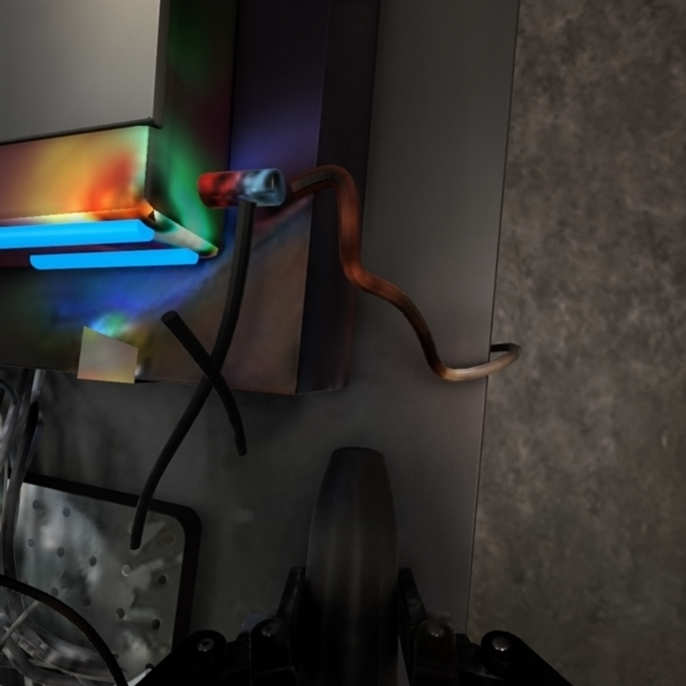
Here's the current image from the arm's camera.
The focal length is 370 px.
Compared with the black cylinder at (368, 640), is the spot at (266, 534) closer to the camera? Format: JSON
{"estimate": false}
Compared with the spot at (581, 136), is the spot at (90, 147) closer to the camera? Format: JSON
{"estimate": true}
Compared with the spot at (309, 321), is the spot at (534, 469) closer to the camera? Format: JSON
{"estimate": false}
Compared with the spot at (295, 494), is the spot at (344, 628) closer to the camera? Format: JSON
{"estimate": true}
What distance is there between the black cylinder at (368, 640) and the spot at (266, 534) (cm)? Format: JSON
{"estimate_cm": 11.0}
Distance from the spot at (534, 469) to the spot at (581, 136) (cm)? Format: JSON
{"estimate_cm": 86.4}
